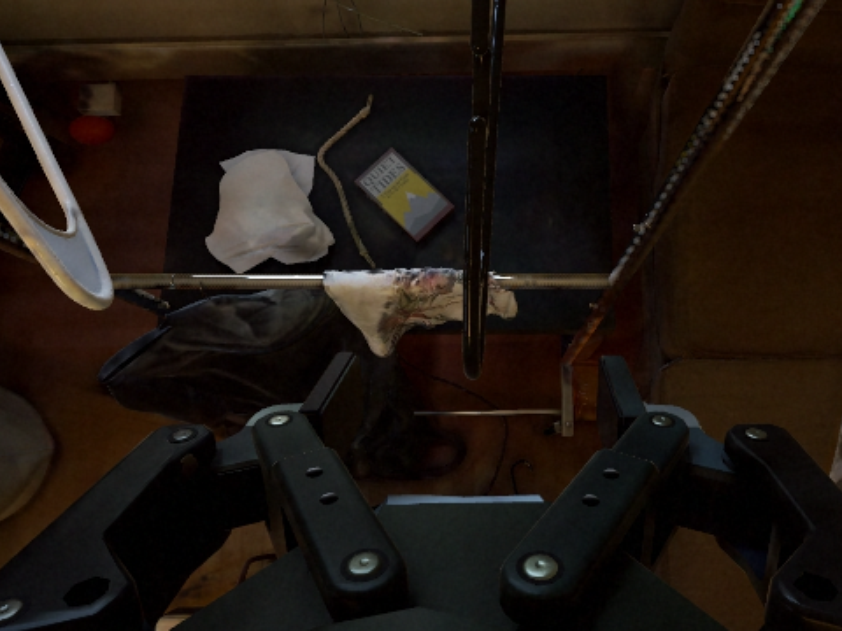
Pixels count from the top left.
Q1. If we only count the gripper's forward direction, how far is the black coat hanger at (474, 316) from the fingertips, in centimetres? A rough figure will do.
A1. about 6cm

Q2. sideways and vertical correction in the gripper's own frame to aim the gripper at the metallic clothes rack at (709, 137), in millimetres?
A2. right 152mm, up 42mm

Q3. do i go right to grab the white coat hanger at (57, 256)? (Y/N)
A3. N

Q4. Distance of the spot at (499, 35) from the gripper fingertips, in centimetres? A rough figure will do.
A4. about 20cm

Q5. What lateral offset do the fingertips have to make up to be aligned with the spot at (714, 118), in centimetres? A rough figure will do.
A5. right 15cm

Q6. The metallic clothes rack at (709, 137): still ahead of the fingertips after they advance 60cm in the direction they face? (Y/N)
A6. N

